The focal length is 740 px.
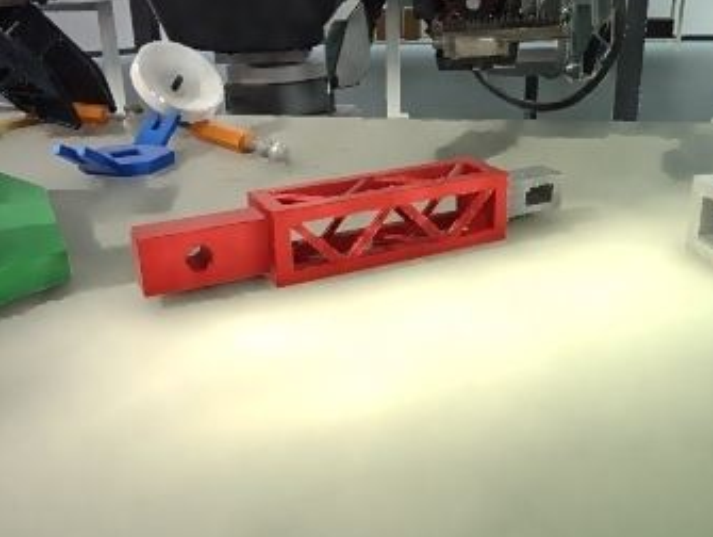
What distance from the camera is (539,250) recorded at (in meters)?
0.223

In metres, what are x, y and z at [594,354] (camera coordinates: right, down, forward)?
(0.053, 0.019, 0.165)

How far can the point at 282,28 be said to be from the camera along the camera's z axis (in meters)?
0.542

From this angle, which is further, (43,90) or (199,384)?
(43,90)

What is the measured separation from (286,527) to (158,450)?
3.3 centimetres

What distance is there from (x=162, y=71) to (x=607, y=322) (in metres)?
0.274

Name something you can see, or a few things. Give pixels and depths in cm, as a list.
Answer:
- blue collar connector (92,163): 30.0 cm
- orange handled metal rod (209,131): 35.8 cm
- dish (164,64): 37.2 cm

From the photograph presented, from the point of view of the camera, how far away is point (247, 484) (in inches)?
5.09

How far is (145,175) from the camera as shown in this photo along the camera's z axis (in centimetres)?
31.5

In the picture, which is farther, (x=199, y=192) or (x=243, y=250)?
(x=199, y=192)

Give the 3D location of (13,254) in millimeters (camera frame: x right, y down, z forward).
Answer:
(-94, -4, 204)

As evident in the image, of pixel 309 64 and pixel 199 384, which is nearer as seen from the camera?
pixel 199 384

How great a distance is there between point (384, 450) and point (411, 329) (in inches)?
1.86

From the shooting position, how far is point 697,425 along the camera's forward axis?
0.140m

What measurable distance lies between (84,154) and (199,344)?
147 millimetres

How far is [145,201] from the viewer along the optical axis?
28.1 centimetres

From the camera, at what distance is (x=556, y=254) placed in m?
0.220

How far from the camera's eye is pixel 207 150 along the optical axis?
355mm
